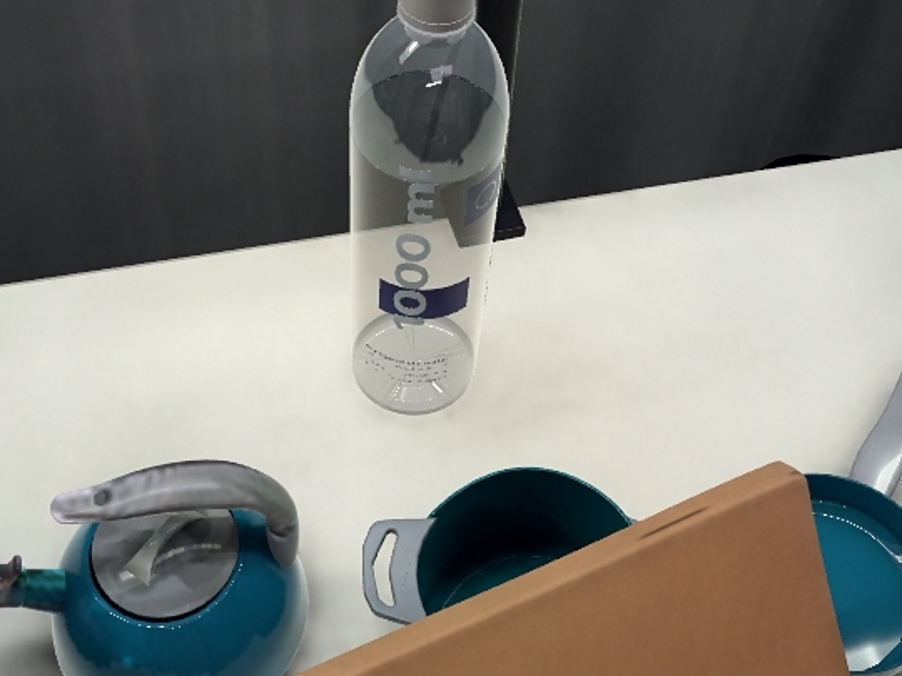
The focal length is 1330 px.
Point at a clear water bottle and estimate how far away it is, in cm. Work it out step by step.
Location: (445, 212)
Endpoints: (350, 211), (496, 211)
Apparent size = 496 - 350 = 146 px
Actual size ≈ 7.0 cm
Depth = focal length * actual size / apparent size = 1330 * 7.0 / 146 = 63.8 cm
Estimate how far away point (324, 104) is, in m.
1.349
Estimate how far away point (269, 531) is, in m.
0.634
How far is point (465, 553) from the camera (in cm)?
69.8
